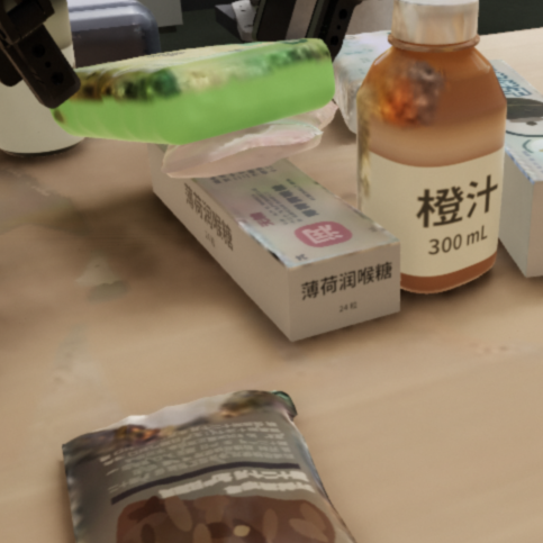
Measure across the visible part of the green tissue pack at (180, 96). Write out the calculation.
True size: about 16.9 cm
Edge pixels: (52, 117), (333, 73)
Size in the image = sqrt((333 - 52)^2 + (117 - 73)^2) = 284 px
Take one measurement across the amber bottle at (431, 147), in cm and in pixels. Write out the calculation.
True size: about 12.1 cm
Edge pixels: (431, 45), (431, 293)
Size in the image = 293 - 45 = 248 px
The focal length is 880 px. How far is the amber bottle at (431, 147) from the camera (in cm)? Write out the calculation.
Distance = focal length * true size / size in the image = 880 * 12.1 / 248 = 42.9 cm
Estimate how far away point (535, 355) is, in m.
0.409
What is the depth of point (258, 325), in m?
0.434
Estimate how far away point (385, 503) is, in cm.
32.6
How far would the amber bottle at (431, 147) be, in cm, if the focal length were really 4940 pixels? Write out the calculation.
Distance = focal length * true size / size in the image = 4940 * 12.1 / 248 = 241.0 cm
